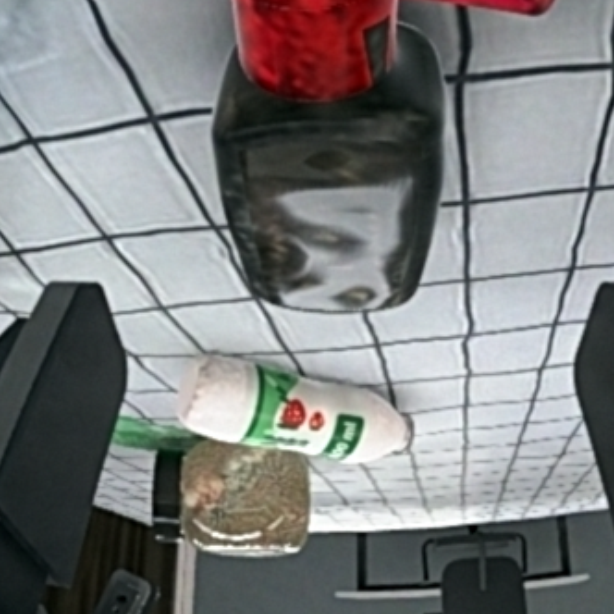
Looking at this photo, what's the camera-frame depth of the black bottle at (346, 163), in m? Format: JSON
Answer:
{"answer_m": 0.118}
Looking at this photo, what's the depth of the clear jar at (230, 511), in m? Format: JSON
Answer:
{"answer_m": 0.359}
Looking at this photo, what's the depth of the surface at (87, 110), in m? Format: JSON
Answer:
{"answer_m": 0.148}
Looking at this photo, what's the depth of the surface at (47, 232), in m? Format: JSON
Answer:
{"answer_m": 0.196}
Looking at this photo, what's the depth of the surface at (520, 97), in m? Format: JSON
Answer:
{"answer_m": 0.140}
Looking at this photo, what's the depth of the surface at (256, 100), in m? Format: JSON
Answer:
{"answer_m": 0.111}
